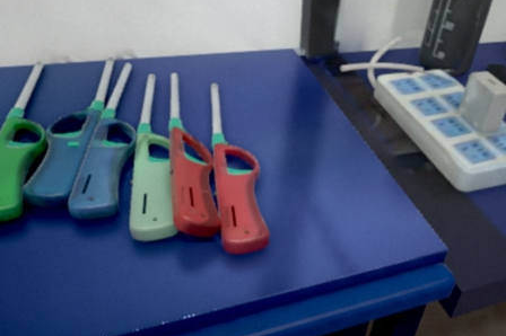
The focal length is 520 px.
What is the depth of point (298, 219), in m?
0.469
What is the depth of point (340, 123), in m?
0.608
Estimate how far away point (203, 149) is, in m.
0.515
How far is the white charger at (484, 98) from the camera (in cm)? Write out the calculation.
True span ≈ 6.4 cm
Opposite edges: (474, 127), (493, 76)
Apparent span = √((493 − 474)² + (127 − 76)²) = 54 px
Distance = focal length × true span / apparent span = 520 × 6.4 / 54 = 61.6 cm
